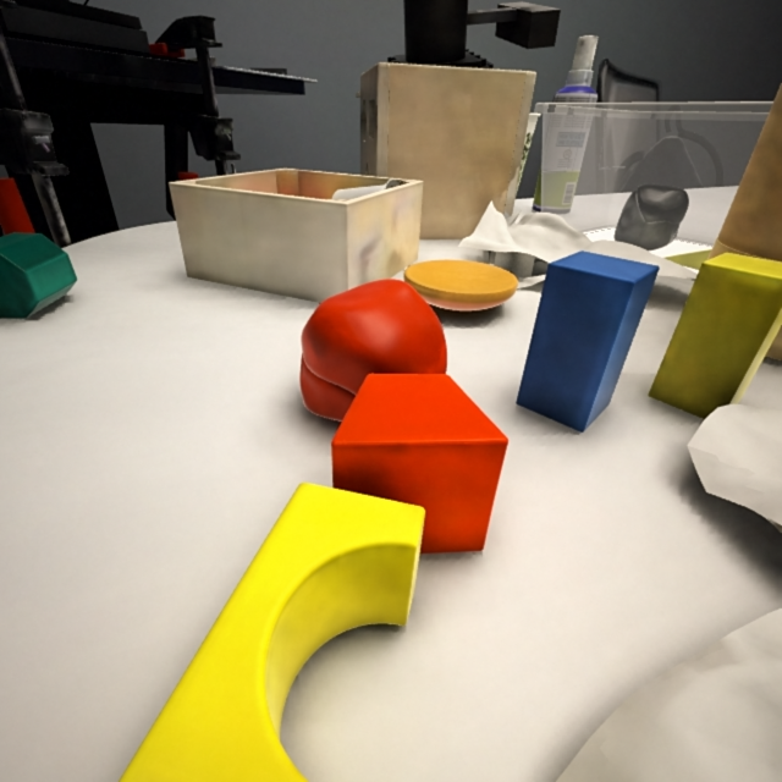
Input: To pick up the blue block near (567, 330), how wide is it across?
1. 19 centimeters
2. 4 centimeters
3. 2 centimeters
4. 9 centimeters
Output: 2
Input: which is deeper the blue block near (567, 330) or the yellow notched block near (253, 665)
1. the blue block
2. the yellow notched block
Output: 1
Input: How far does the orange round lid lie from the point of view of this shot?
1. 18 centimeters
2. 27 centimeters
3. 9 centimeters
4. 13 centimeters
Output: 2
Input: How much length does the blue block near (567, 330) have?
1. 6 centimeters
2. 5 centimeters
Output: 1
